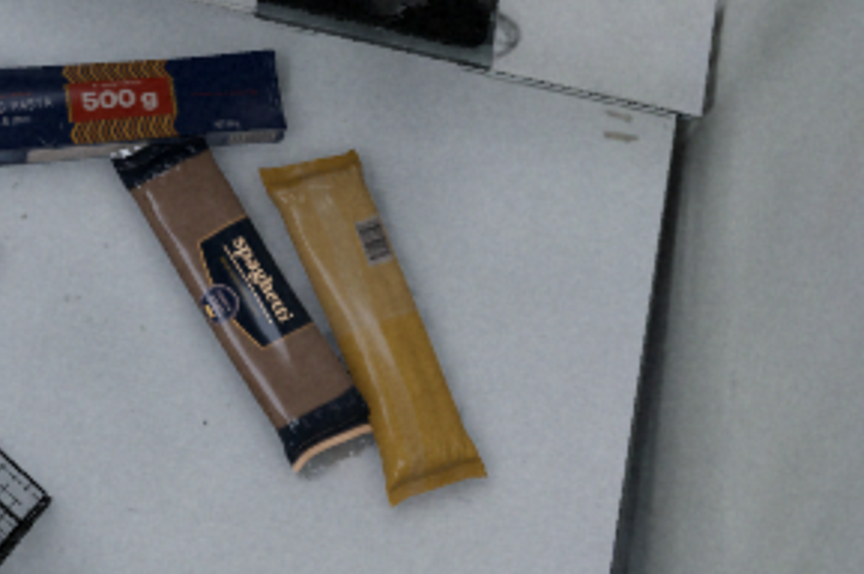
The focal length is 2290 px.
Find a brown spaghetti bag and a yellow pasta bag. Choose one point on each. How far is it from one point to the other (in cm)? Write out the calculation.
Brown spaghetti bag: at (297, 402), depth ≈ 183.2 cm
Yellow pasta bag: at (408, 378), depth ≈ 184.6 cm
Difference across the image ≈ 9.2 cm
Depth difference = 184.6 - 183.2 = 1.4 cm
Total distance = √(difference across the image² + depth difference²) = √(9.2² + 1.4²) = 9.3 cm
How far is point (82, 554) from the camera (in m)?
1.816
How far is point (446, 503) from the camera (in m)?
1.869
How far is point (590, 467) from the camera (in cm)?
189.3
